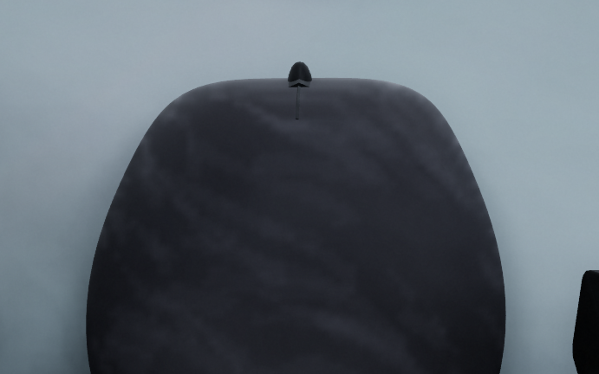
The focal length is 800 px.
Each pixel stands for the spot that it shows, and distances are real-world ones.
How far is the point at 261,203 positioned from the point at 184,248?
0.043 ft

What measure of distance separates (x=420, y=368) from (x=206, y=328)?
0.029 m

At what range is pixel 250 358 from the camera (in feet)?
0.344

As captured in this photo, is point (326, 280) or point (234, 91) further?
point (234, 91)

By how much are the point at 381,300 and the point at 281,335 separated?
0.015 meters

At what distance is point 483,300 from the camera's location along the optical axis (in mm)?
116

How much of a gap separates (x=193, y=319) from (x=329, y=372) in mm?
20

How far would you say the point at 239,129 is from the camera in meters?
0.138

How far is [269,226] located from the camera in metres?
0.116

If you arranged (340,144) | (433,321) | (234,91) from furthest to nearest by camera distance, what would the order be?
(234,91) → (340,144) → (433,321)

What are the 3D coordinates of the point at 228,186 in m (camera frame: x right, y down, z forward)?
(-0.011, 0.000, 0.123)

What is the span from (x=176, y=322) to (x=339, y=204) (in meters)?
0.029

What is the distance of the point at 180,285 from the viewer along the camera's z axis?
0.367 ft

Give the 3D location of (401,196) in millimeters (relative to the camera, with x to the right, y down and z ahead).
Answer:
(16, 1, 123)

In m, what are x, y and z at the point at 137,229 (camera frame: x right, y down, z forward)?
(-0.025, 0.007, 0.123)

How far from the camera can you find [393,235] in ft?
0.381

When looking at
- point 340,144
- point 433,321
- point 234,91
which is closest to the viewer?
point 433,321

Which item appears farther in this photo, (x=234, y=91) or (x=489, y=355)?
(x=234, y=91)

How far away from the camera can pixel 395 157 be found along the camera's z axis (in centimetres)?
13.2

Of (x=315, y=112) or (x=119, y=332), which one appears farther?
(x=315, y=112)

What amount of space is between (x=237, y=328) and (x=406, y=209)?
32 mm

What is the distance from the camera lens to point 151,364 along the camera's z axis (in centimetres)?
10.8

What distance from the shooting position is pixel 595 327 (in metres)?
0.109
